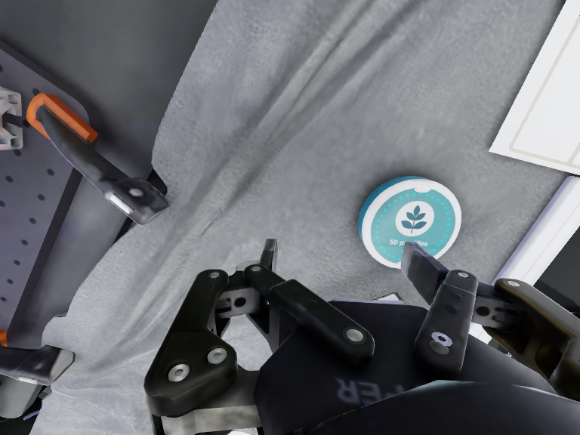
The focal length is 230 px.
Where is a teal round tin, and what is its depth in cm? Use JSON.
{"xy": [401, 203], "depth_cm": 18.2}
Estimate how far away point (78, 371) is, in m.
0.268
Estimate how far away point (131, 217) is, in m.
0.166
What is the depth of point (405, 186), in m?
0.177
